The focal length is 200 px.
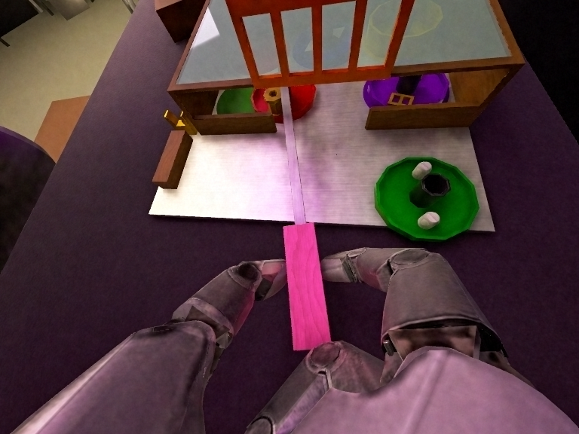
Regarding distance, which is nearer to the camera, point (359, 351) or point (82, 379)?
point (82, 379)

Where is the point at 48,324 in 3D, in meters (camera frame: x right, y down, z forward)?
(-0.228, 0.102, 0.186)

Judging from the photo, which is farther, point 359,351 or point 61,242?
point 61,242

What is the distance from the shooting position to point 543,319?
13.3 cm

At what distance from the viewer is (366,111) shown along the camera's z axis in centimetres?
20.9

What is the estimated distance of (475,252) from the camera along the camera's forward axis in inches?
6.05

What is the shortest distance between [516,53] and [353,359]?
22.3 cm

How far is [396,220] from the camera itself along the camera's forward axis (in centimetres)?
16.2

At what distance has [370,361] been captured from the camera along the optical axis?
0.06 metres

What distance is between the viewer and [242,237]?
0.614 feet

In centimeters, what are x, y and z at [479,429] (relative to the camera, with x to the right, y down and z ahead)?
(2.1, 2.4, 2.2)

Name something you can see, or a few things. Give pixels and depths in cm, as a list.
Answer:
- pink block (301,280): 10.3 cm
- green dish (434,207): 16.1 cm

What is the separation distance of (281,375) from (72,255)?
0.807 feet

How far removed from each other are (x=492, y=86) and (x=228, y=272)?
0.761 feet

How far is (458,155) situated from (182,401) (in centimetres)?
24.1

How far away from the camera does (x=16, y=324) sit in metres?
0.19

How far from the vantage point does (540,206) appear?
0.16 meters

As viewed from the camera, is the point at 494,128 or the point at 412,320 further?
the point at 494,128
